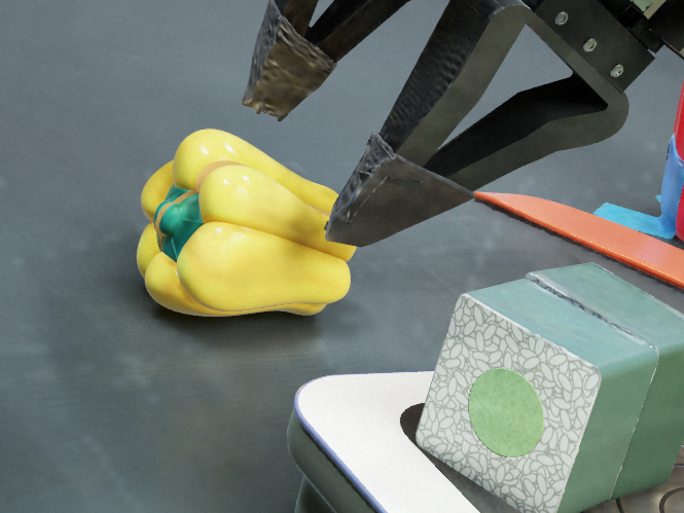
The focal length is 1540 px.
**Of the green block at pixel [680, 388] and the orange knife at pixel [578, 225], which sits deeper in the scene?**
the orange knife

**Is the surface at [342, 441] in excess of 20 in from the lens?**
no

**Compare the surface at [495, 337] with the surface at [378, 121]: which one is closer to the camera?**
the surface at [495, 337]

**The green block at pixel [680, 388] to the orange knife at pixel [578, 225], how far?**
10.5 in

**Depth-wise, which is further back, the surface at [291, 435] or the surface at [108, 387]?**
the surface at [108, 387]

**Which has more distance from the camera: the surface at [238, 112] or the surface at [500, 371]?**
the surface at [238, 112]

